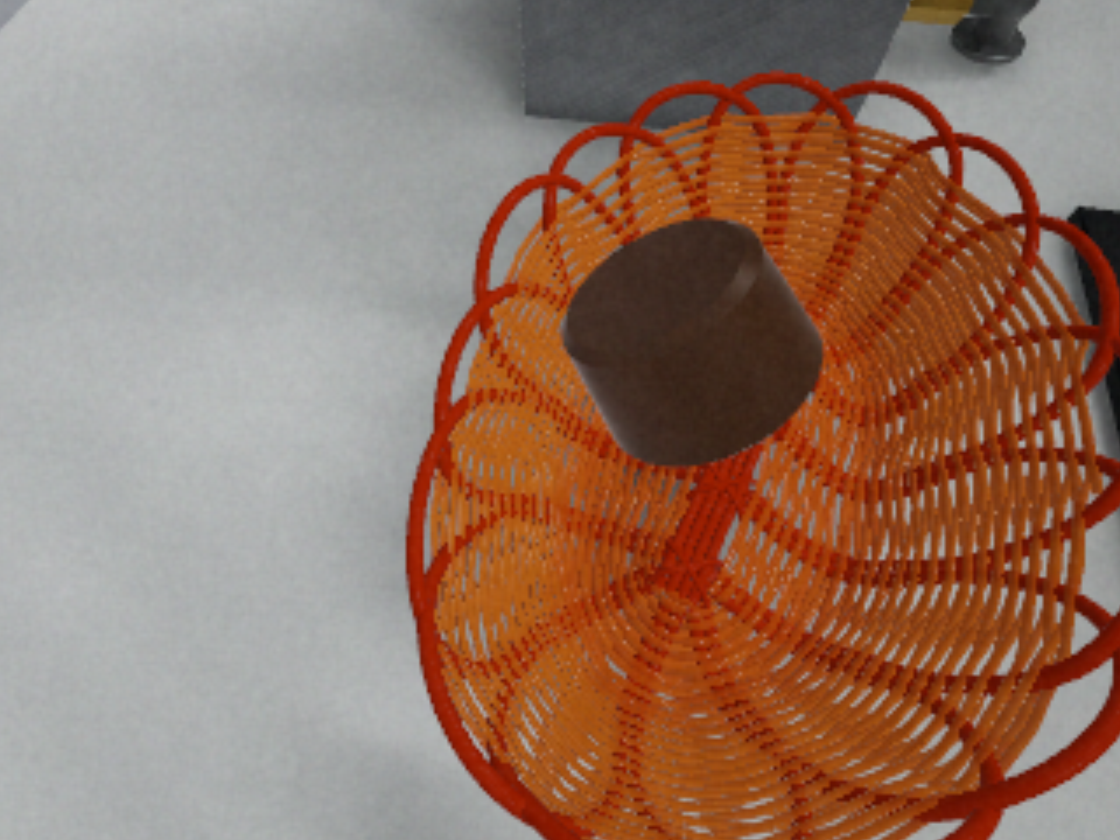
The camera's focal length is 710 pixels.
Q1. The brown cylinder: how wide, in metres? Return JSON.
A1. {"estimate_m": 0.048}

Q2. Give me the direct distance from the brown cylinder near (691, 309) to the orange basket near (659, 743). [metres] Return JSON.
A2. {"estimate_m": 0.086}

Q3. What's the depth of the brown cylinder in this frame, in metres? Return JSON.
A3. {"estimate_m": 0.142}

